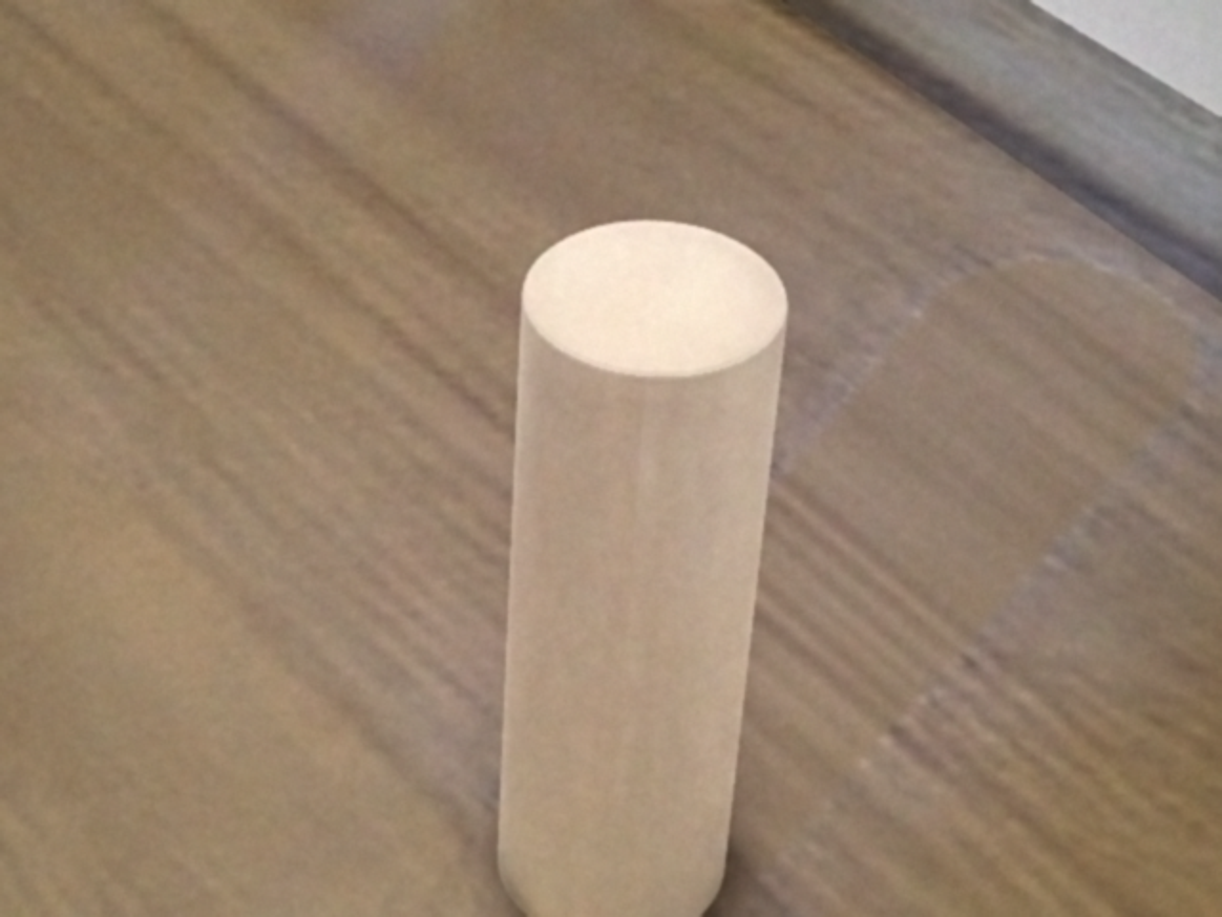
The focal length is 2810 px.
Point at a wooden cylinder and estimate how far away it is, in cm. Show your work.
Location: (632, 341)
Edge pixels: (510, 564), (757, 575)
Apparent span = √((757 - 510)² + (575 - 564)²) = 247 px
True span ≈ 2.9 cm
Distance = focal length × true span / apparent span = 2810 × 2.9 / 247 = 33.0 cm
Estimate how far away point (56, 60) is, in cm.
51.8
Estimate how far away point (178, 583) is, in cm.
40.8
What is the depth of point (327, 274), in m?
0.47
